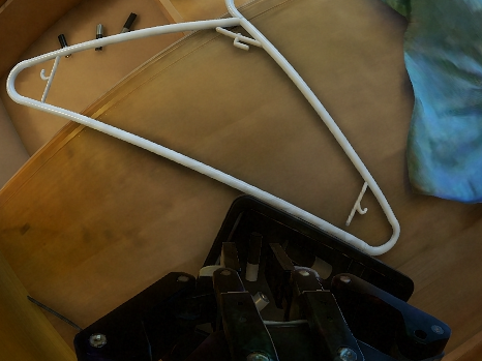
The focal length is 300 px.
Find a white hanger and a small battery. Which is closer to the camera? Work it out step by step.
White hanger: pixel (288, 69), depth ≈ 21.1 cm
Small battery: pixel (255, 250), depth ≈ 25.1 cm
Depths: 21.1 < 25.1
Closer to the camera: white hanger
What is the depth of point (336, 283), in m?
0.12
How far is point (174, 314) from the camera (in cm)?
12.2
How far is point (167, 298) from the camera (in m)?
0.10
